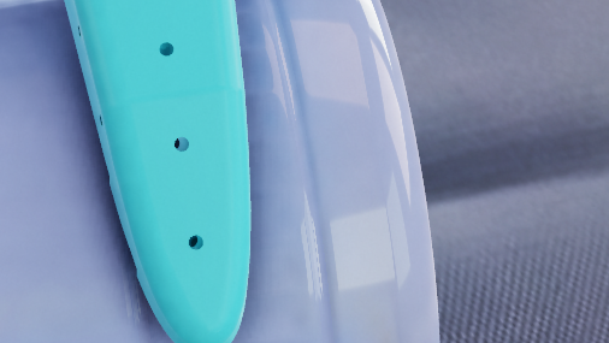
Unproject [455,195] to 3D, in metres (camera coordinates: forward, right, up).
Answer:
(0.503, 0.024, -0.004)

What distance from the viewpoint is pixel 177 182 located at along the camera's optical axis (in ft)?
1.027

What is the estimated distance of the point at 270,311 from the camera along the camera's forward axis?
12.81 inches

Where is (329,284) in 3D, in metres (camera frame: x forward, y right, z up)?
(0.325, 0.003, -0.012)

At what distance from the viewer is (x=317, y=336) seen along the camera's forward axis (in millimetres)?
326

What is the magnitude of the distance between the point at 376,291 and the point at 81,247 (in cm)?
3.1

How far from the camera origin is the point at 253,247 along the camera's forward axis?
32.4cm

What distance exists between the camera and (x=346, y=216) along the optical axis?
32.5 cm

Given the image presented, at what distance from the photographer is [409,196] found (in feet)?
1.076

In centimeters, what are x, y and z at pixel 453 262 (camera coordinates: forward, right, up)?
(48.4, 2.3, -1.4)

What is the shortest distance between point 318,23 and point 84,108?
0.088 feet

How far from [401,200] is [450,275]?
15.5 centimetres

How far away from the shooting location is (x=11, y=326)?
1.059ft

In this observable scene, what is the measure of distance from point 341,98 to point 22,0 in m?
0.038

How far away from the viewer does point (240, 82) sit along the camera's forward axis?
1.034 feet

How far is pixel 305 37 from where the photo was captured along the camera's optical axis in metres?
0.331
